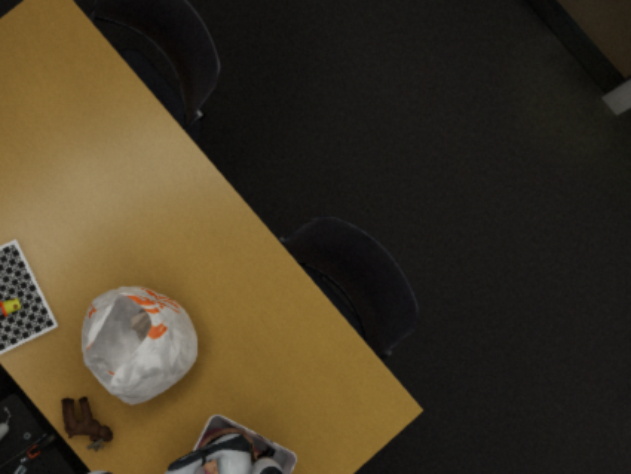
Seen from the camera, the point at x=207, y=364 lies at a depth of 3.51 m.
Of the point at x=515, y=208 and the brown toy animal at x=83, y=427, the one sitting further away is the point at x=515, y=208.
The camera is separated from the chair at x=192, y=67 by 3.62 m.
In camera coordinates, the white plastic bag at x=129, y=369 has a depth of 3.26 m.
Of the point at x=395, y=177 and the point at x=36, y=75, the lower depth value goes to the point at x=36, y=75.
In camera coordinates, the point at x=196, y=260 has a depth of 3.55 m.
